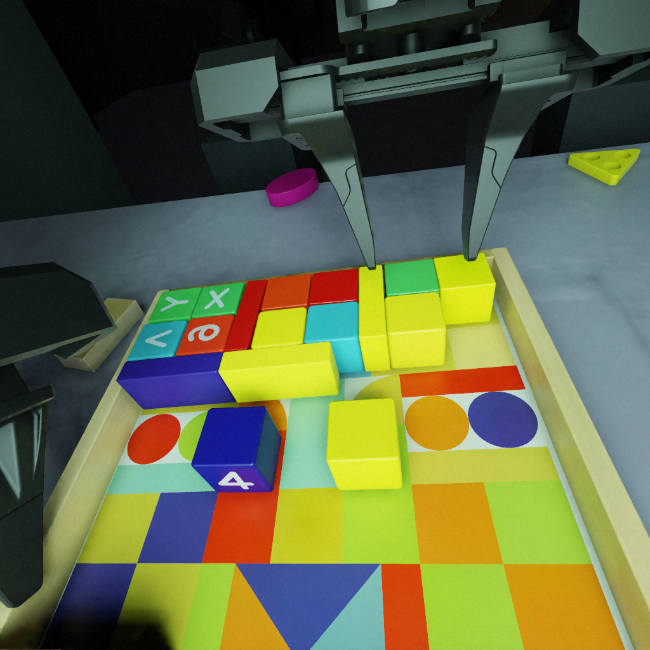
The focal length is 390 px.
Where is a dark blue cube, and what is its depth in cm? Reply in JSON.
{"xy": [246, 457], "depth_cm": 16.3}
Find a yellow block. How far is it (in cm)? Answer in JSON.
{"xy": [427, 331], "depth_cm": 19.3}
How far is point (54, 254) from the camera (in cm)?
41.3
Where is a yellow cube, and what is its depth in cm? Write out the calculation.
Pixel: (374, 428)
Endpoints: (359, 399), (365, 489)
Size in pixels = √((365 − 359)² + (489 − 399)²) = 90 px
Physical size ≈ 3.9 cm
Distance = focal length × physical size / size in pixels = 390 × 3.9 / 90 = 16.9 cm
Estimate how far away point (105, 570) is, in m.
0.170
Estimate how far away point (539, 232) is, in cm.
28.5
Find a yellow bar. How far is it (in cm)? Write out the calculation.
Pixel: (270, 381)
Endpoints: (222, 379), (337, 367)
Size in pixels = √((337 − 222)² + (379 − 367)²) = 116 px
Physical size ≈ 6.0 cm
Distance = focal length × physical size / size in pixels = 390 × 6.0 / 116 = 20.2 cm
